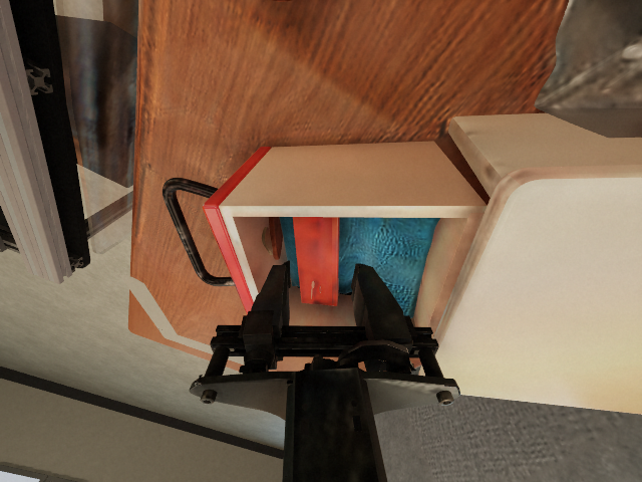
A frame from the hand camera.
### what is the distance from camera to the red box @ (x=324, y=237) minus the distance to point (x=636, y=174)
3.2 inches

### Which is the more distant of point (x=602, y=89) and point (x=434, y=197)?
point (x=602, y=89)

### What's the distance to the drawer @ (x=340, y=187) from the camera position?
4.5 inches

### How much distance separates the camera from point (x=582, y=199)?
2.8 inches

